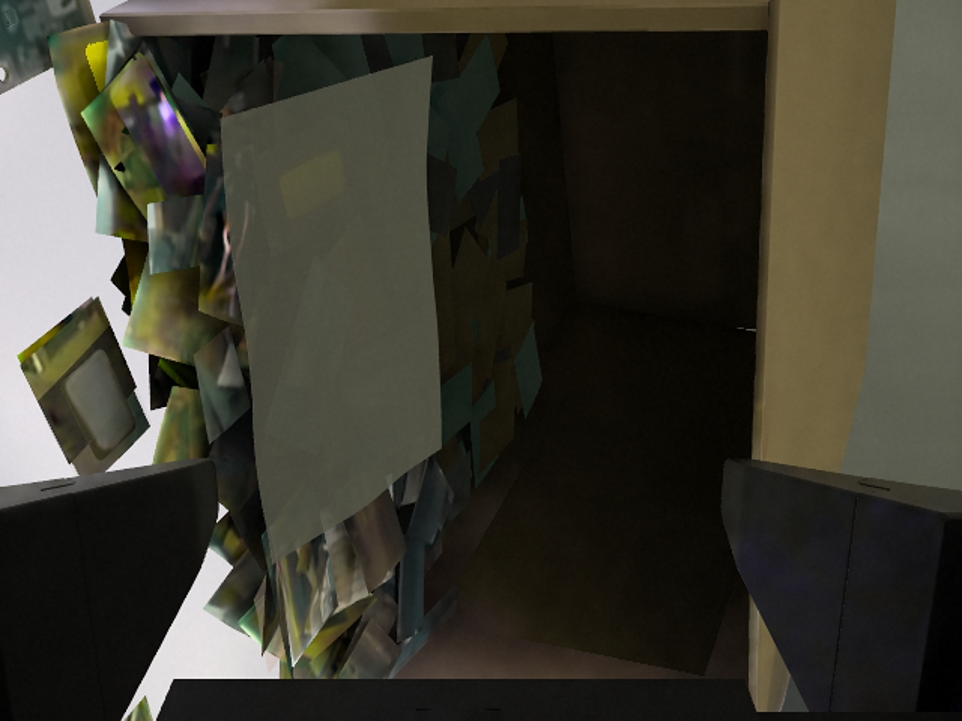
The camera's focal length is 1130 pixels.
Q1. Estimate how far point (248,524) sits to the left or right of the gripper tips. I need it in mm. Count left as positive.
A1. 61

Q2. Point (215,176) sits on which side of the fingers, left or right?
A2. left

Q3. Work out how far point (215,176) is from the camera's viewpoint. I need it in mm.
A3. 270

Q4. How far across, left or right, is point (244,362) from the jaws (mm)? Count left as positive.
A4. 61

Q5. What vertical correction in the tool frame aligns the tool tip with point (248,524) (mm)? Use signs: + is up.
A5. -61

Q6. Which direction along the image's vertical axis must the gripper shift to point at point (215,176)?
A6. up

